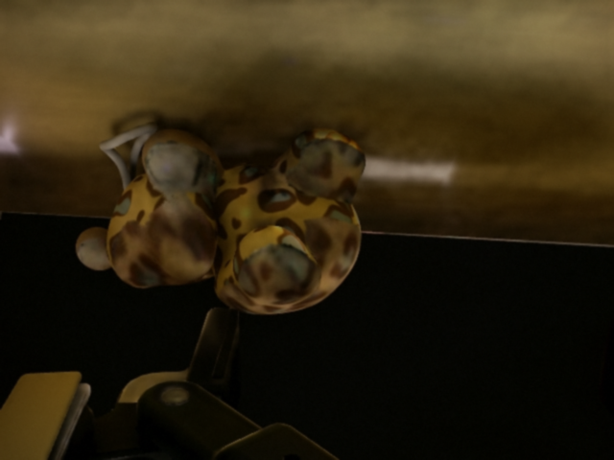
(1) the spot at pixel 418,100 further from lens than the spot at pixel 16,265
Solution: nope
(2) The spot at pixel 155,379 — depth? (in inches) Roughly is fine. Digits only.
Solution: 5
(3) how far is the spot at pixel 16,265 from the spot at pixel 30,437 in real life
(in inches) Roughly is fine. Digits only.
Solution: 5
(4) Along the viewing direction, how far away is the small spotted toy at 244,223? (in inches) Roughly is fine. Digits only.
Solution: 6
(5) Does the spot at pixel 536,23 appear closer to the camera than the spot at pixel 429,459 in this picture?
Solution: yep
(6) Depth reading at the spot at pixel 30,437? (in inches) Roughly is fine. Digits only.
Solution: 4
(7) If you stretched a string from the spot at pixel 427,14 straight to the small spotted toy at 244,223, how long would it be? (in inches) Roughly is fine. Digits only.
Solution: 2
